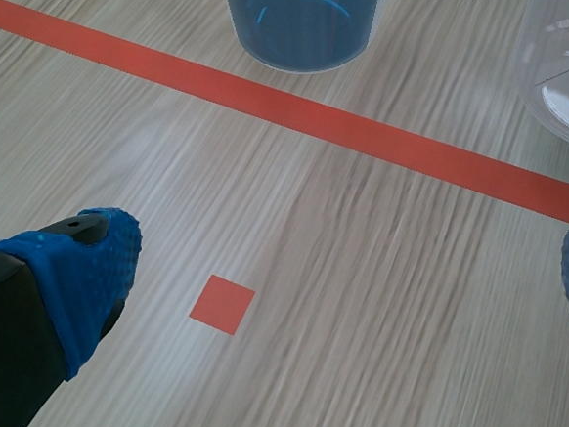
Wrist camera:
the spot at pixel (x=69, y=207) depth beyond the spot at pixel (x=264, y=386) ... 4 centimetres
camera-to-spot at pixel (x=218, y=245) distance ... 22 centimetres
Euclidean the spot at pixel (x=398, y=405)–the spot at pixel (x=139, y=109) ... 18 centimetres
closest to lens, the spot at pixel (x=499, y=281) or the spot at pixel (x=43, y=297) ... the spot at pixel (x=43, y=297)
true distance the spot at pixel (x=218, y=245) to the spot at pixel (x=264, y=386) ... 6 centimetres
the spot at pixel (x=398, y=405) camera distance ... 19 centimetres
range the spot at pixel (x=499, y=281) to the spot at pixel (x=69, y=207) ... 18 centimetres
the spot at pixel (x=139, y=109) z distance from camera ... 26 centimetres
